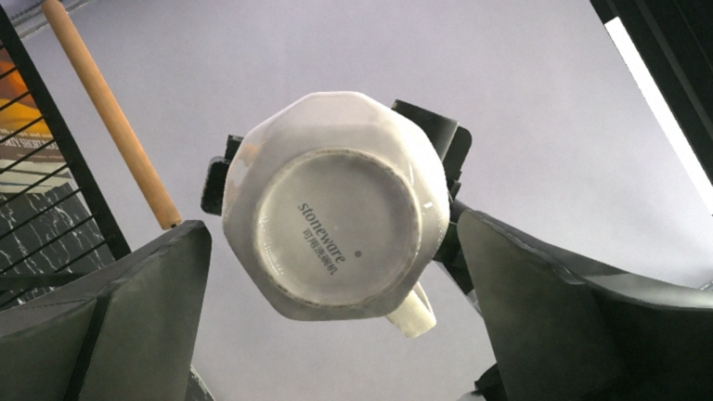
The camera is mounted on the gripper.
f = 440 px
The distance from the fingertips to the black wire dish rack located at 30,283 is 8.5 in.
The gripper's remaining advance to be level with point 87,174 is 7.1 in.
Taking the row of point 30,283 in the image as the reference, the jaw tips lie above it.
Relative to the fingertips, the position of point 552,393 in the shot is lower.
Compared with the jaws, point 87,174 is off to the left.
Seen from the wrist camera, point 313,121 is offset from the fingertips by 0.2 in left.
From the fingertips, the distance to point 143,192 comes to 12.0 in.
